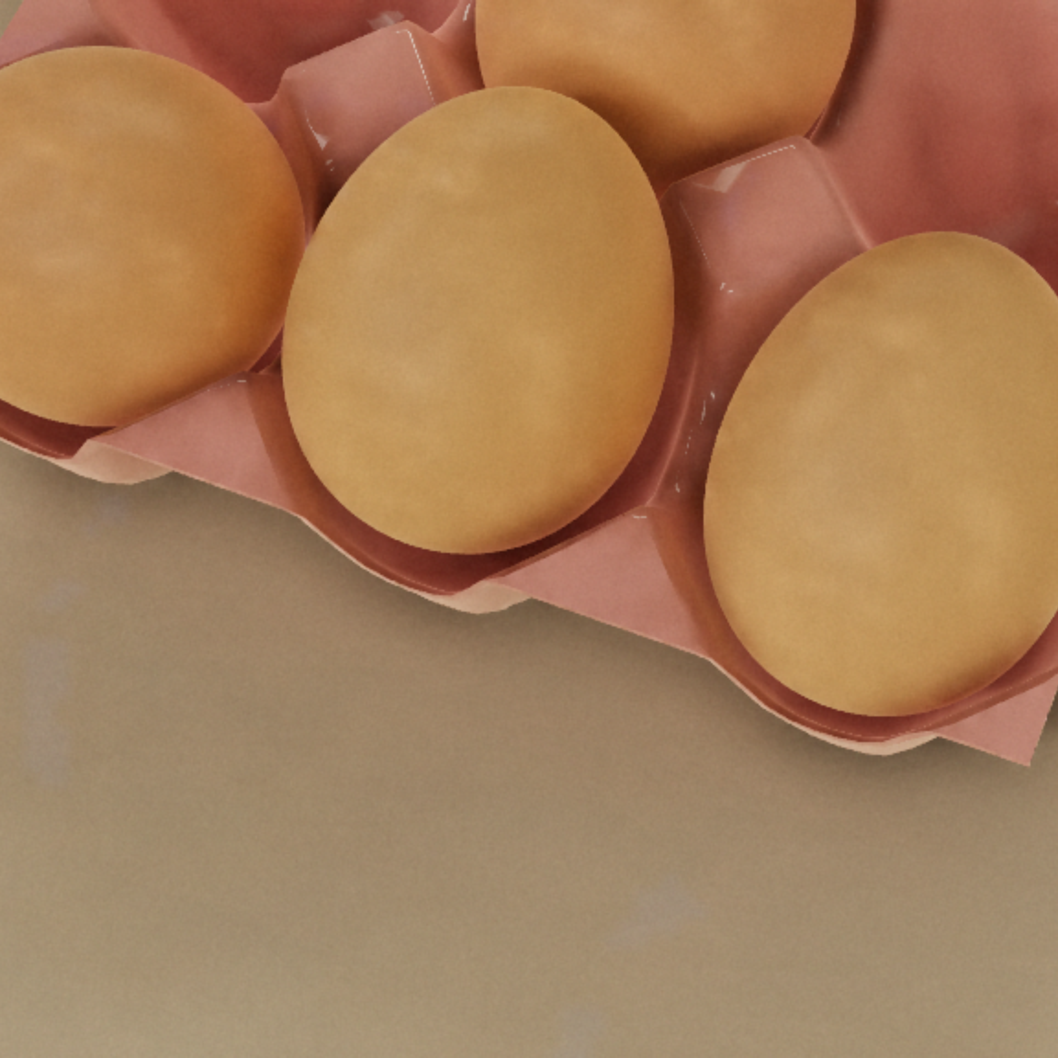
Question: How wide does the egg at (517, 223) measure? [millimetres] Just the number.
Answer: 39

